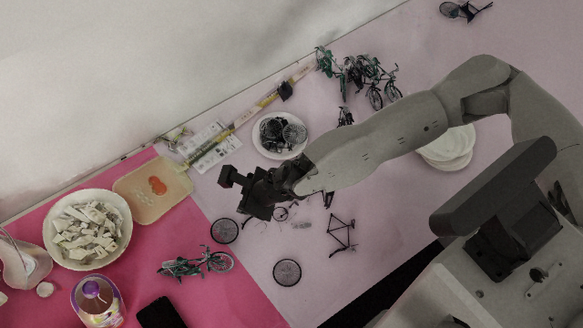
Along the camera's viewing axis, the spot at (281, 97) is 1.65 m out.
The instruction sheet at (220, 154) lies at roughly 1.56 m from the camera.
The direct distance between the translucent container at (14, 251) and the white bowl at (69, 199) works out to 0.19 m.
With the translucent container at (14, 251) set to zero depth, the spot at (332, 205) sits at 0.22 m.
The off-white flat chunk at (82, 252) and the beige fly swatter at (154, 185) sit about 0.24 m from each other.
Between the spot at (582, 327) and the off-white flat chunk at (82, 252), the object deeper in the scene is the off-white flat chunk at (82, 252).
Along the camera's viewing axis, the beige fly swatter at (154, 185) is 1.50 m out.
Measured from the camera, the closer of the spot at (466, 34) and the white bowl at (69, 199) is the white bowl at (69, 199).
